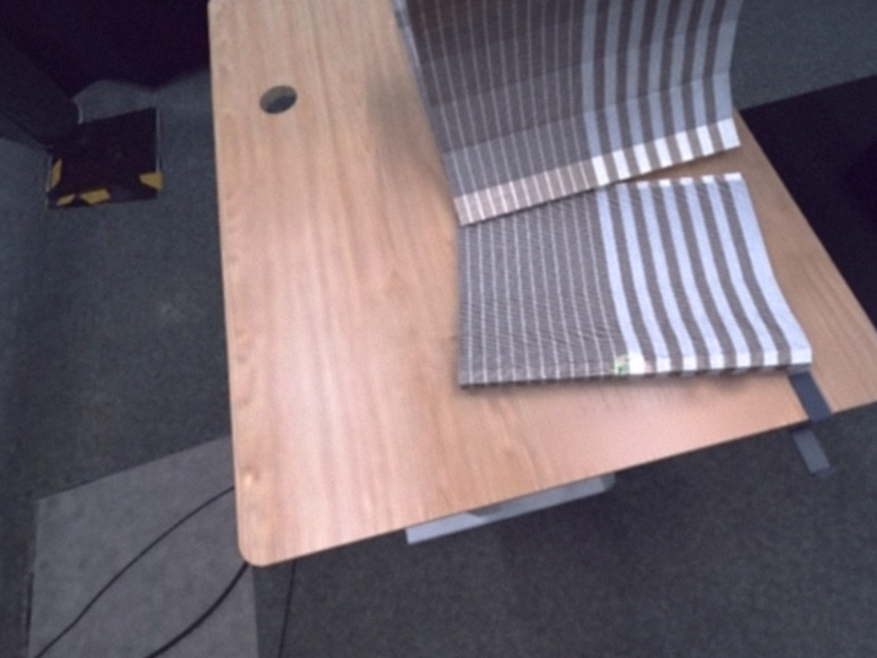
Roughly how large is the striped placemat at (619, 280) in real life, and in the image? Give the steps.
True size ≈ 30.3 cm
Edges: (458, 290), (771, 271)
Size in the image = √((771 − 458)² + (290 − 271)²) = 314 px
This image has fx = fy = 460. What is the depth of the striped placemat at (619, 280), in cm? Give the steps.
Depth = focal length × true size ÷ size in the image = 460 × 30.3 ÷ 314 = 44.4 cm
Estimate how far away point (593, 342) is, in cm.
41.4
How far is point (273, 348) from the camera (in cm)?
46.3
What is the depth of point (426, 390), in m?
0.43
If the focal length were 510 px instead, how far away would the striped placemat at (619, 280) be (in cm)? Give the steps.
Depth = focal length × true size ÷ size in the image = 510 × 30.3 ÷ 314 = 49.2 cm
